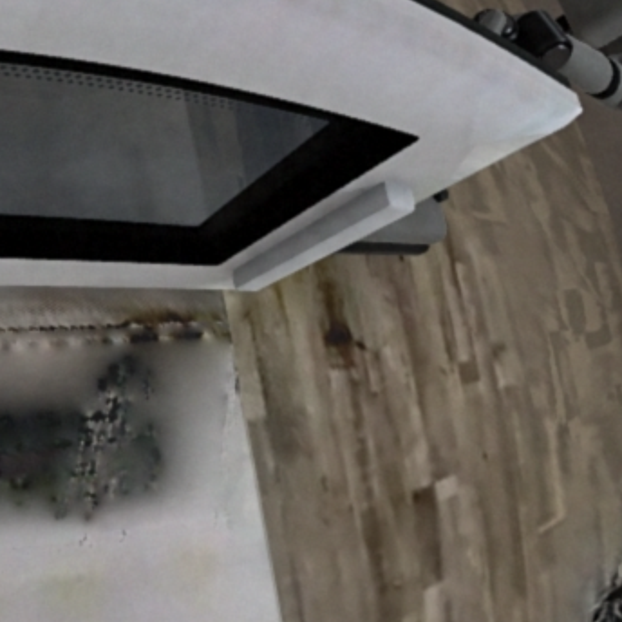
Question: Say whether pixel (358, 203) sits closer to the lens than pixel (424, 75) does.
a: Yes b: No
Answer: b

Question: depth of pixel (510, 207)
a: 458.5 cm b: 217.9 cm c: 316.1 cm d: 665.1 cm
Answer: b

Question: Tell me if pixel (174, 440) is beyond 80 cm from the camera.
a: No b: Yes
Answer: a

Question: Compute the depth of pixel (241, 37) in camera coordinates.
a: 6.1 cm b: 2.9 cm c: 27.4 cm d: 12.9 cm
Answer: d

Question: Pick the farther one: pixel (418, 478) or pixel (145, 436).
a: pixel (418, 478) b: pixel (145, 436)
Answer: a

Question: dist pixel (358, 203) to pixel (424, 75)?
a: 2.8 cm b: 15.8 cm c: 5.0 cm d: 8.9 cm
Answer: d

